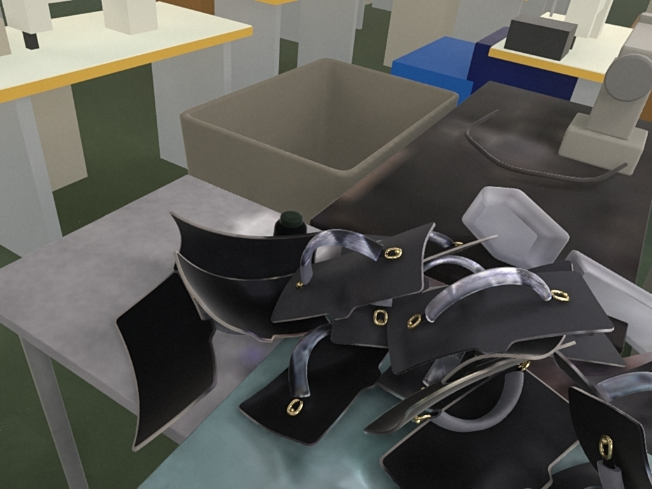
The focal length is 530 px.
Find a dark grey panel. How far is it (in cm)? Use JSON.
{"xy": [404, 250], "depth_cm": 68.9}
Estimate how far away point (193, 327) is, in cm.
72.2
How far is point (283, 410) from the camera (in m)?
0.67
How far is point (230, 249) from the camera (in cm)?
85.0
